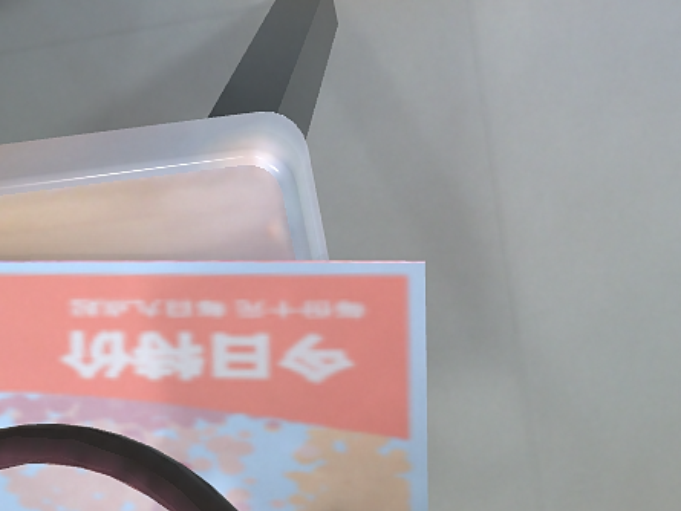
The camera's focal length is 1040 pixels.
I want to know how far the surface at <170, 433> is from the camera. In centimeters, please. It's roughly 19.9 cm from the lens.
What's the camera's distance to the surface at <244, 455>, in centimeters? The surface at <244, 455> sits about 20.1 cm away.
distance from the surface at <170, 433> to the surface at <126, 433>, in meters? I'd say 0.008 m.
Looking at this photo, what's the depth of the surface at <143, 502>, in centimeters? 20.7 cm.
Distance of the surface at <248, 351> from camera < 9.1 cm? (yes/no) no
